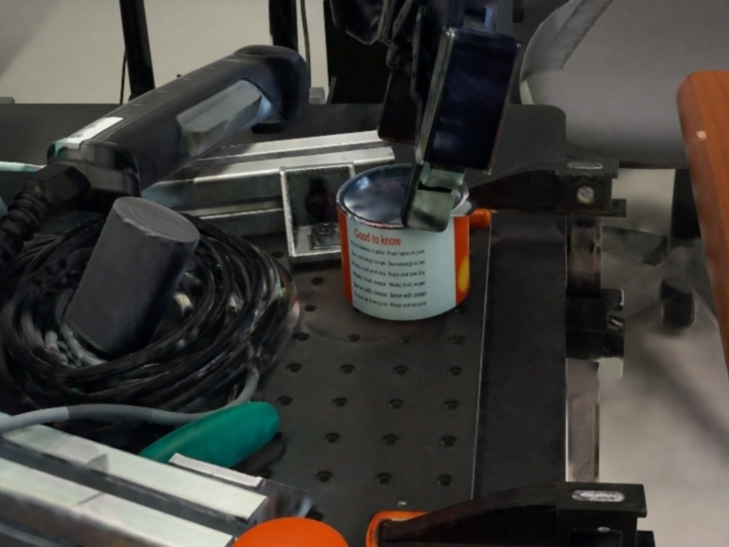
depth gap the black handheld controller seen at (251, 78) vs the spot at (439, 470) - 20.0 centimeters
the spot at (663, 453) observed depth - 166.7 centimeters
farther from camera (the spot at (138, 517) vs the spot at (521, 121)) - the spot at (521, 121)
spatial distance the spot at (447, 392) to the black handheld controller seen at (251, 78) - 24.9 centimeters
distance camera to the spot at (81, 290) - 61.1 centimeters
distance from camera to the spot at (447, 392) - 59.5 centimeters
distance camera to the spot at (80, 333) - 61.0 centimeters
